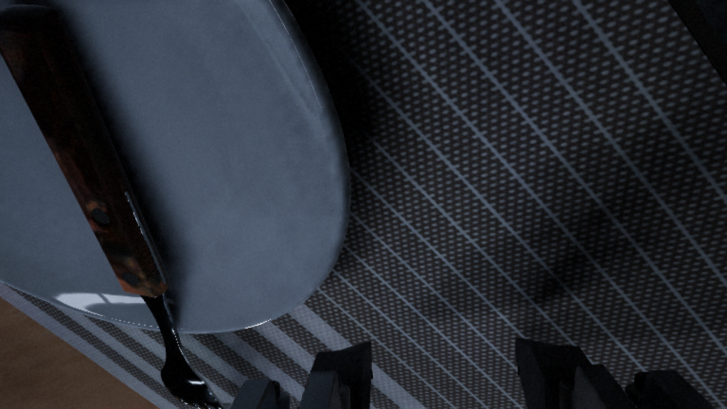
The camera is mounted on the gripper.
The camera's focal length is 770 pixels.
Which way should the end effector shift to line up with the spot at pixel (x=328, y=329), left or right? left
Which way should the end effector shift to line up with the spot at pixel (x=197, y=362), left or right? left
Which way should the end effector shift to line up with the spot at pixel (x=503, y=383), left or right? right
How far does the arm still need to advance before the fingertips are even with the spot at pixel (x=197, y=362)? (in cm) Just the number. 8.2
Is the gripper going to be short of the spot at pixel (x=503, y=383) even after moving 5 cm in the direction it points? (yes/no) no
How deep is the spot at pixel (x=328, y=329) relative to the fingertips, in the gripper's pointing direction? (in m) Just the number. 0.033
